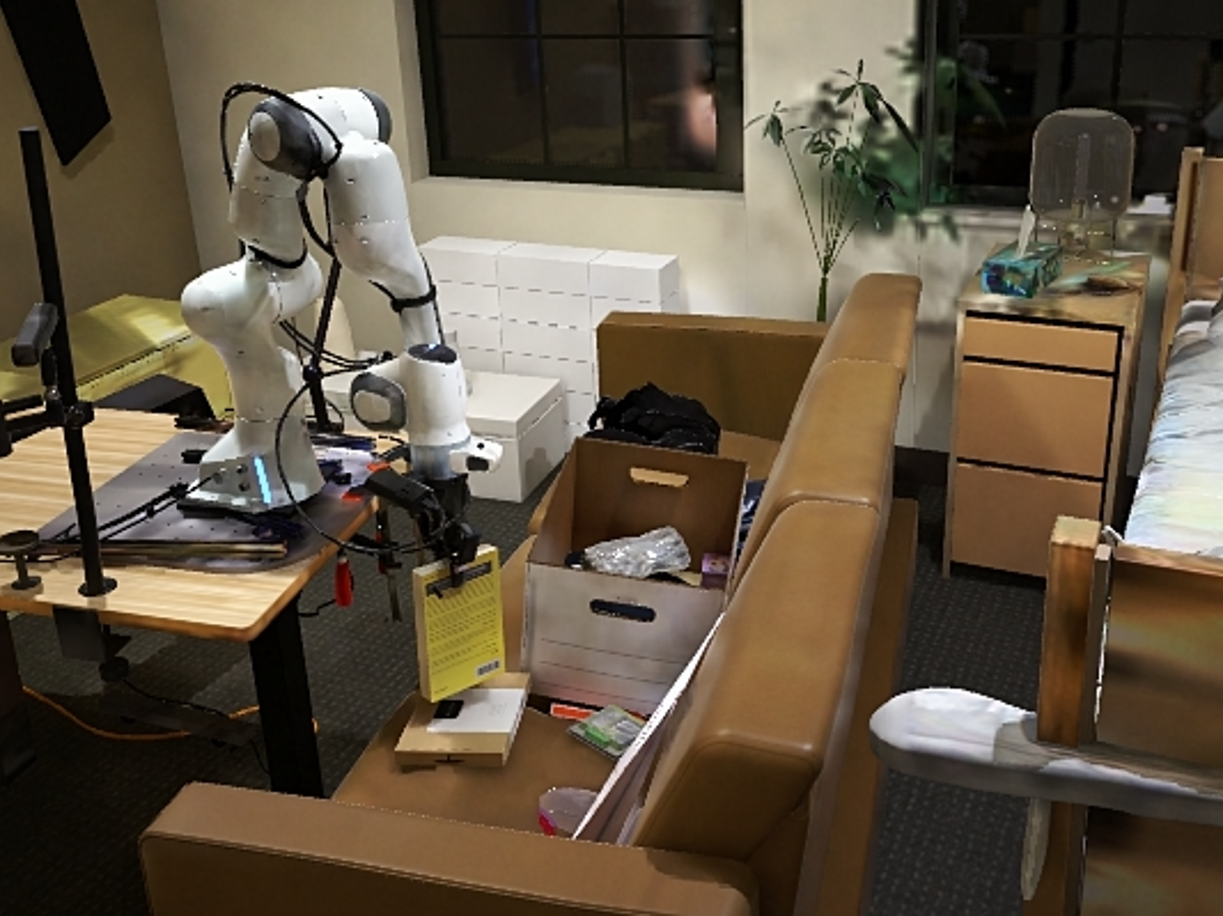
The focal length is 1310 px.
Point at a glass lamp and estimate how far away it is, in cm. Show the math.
Position in the image: (1070, 173)
Edge pixels: (1030, 181), (1130, 190)
Apparent size = √((1130 - 1030)² + (190 - 181)²) = 100 px
True size ≈ 23.1 cm
Depth = focal length × true size / apparent size = 1310 × 23.1 / 100 = 302.6 cm
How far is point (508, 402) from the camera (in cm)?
382.9
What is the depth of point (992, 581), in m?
3.26
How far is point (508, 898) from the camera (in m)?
1.37
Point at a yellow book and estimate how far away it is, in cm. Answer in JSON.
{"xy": [457, 637], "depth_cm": 194.6}
